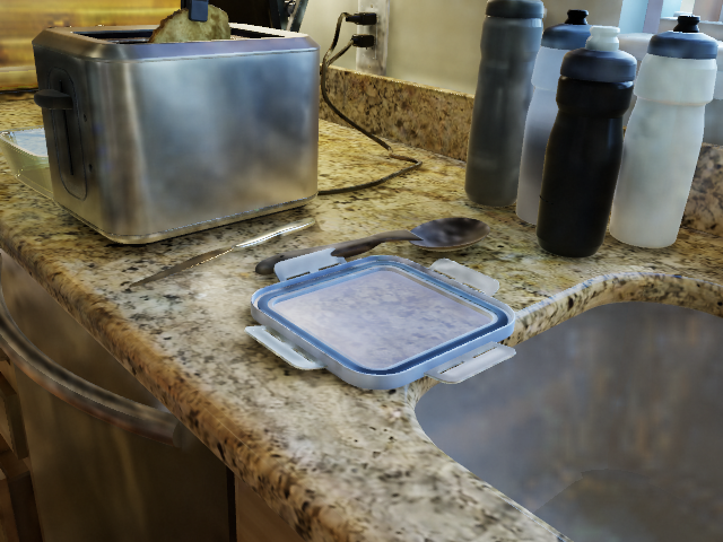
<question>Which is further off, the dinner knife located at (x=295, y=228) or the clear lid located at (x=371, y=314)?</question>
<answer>The dinner knife</answer>
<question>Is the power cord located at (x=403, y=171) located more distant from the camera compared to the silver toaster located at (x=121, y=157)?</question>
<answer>Yes</answer>
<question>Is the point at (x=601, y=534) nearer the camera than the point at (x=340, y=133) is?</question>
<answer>Yes</answer>
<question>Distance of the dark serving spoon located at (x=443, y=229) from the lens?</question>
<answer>0.764 m</answer>
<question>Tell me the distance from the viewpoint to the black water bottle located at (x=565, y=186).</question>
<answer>0.699 m</answer>
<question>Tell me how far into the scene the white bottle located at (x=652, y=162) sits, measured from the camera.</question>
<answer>0.728 m</answer>
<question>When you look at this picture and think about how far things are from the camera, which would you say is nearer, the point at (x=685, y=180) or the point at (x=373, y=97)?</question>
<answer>The point at (x=685, y=180)</answer>
